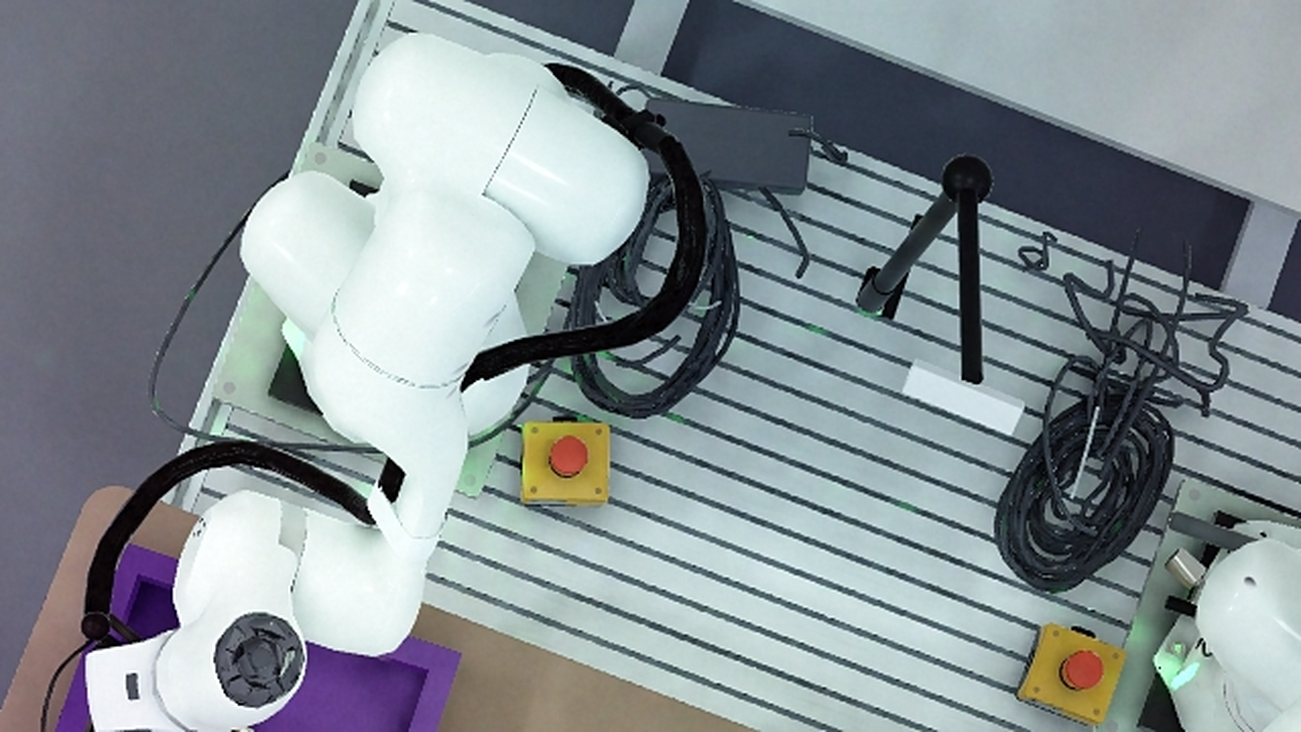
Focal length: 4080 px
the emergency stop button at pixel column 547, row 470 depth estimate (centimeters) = 355
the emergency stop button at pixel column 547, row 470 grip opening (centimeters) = 8
